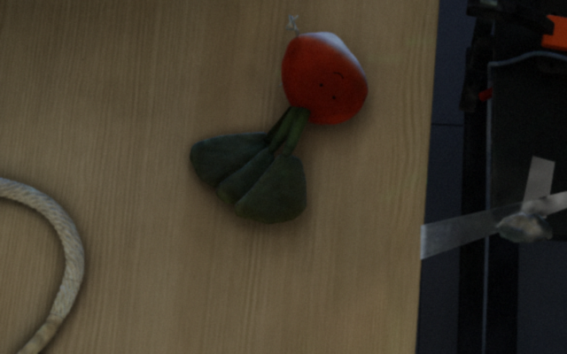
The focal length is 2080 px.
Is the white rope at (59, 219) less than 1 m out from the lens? No
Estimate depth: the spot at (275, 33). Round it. About 1.9 m
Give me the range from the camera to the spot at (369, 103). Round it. About 1.9 m
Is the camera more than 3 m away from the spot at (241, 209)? No
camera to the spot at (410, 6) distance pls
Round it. About 1.9 m
